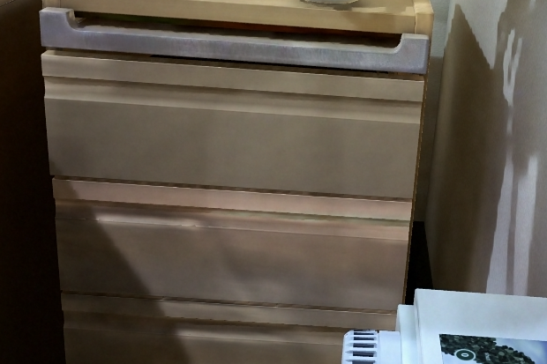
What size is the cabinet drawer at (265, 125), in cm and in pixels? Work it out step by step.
True span ~ 38.5 cm
Edge pixels: (45, 111), (418, 136)
Span in the image = sqrt((418 - 45)**2 + (136 - 111)**2) = 374 px
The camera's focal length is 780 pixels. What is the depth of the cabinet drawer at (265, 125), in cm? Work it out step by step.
Depth = focal length * true span / span in the image = 780 * 38.5 / 374 = 80.3 cm
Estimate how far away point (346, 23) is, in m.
0.79
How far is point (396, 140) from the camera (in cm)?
80.8
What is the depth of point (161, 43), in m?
0.77
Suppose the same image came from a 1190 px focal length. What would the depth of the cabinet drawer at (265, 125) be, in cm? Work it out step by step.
Depth = focal length * true span / span in the image = 1190 * 38.5 / 374 = 122.5 cm
